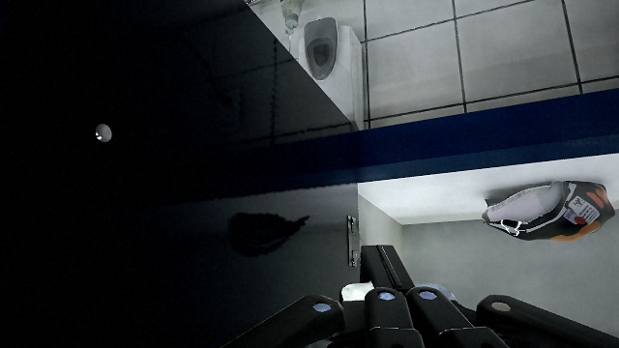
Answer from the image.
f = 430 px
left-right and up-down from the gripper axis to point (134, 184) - left by 0.111 meters, then up by 0.022 meters
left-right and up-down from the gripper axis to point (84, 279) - left by 0.121 meters, then down by 0.010 meters
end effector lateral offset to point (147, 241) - left by 0.106 meters
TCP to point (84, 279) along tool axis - 0.013 meters
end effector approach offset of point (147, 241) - 0.049 meters
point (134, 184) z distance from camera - 0.212 meters
